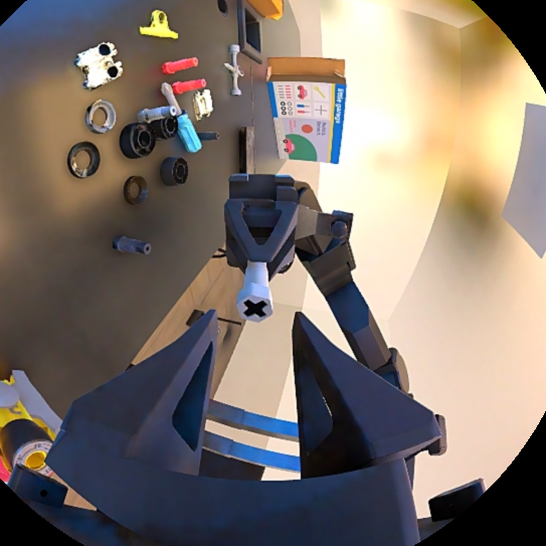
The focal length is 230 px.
The gripper must shift which way to line up with the black ring located at (94,165), left or right? Format: JSON -> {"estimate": "left"}
What's the along-axis gap between the gripper tips and the blue screwdriver located at (185,127)? In cm, please. Round it. Format: JSON -> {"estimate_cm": 28}
By how much should the gripper move forward to bring its tips level with the black ring located at (94,165)? In cm, please. Round it. Format: JSON -> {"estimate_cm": 13}
For the gripper to line up with the blue screwdriver located at (185,127), what vertical move in the gripper frame is needed? In cm, please. Round it. Format: JSON Positive means down. -> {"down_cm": -10}
Estimate the left/right move needed to align the gripper with the blue screwdriver located at (185,127). In cm, please. Round it. Format: JSON Use signs: + is right. -> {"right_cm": -11}
What distance is the white bolt located at (250,306) from the robot's fingertips? In cm, please. Round it. Format: JSON -> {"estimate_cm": 2}
I need to line up with the spot at (159,12). How far sideways? In cm, please. Round it. Format: JSON Count right as positive. -> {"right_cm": -14}
